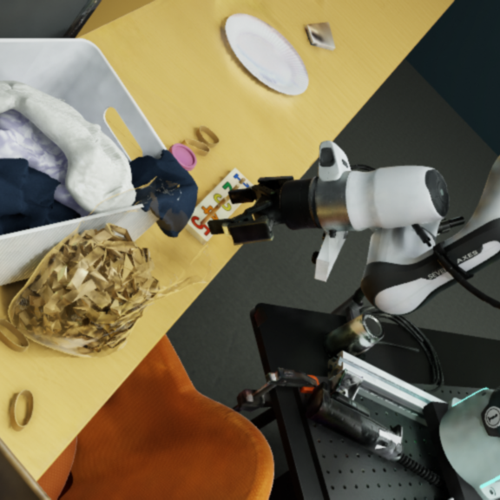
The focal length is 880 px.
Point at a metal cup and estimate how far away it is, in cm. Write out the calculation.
Position in the image: (360, 328)
Opposite edges: (326, 354), (381, 324)
Size in the image = sqrt((381 - 326)^2 + (354 - 324)^2) = 63 px
Real size: about 10.9 cm
Depth = focal length * real size / size in the image = 880 * 10.9 / 63 = 152.3 cm
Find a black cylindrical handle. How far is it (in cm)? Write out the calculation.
Position in the image: (333, 409)
Opposite edges: (309, 396), (403, 450)
Size in the image = sqrt((403 - 309)^2 + (450 - 396)^2) = 108 px
Real size: about 17.8 cm
Depth = focal length * real size / size in the image = 880 * 17.8 / 108 = 145.0 cm
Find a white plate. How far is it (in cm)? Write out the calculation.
Position in the image: (262, 43)
Opposite edges: (229, 16), (303, 91)
Size in the image = sqrt((303 - 229)^2 + (91 - 16)^2) = 105 px
Real size: about 22.7 cm
Depth = focal length * real size / size in the image = 880 * 22.7 / 105 = 190.2 cm
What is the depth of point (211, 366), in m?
2.382
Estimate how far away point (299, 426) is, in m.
1.384
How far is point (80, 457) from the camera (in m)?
1.466
